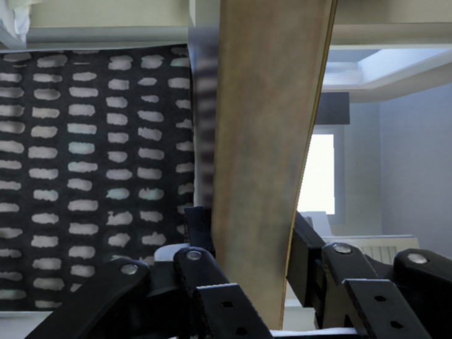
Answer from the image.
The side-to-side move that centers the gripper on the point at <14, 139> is 9.3cm to the left.
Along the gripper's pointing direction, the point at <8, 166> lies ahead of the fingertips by 2.6cm.
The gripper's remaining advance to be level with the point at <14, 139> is 3.1cm.
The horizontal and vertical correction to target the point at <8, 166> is 9.5cm to the left and 1.9cm up.
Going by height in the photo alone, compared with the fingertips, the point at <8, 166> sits higher.
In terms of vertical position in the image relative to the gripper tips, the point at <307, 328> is further down.
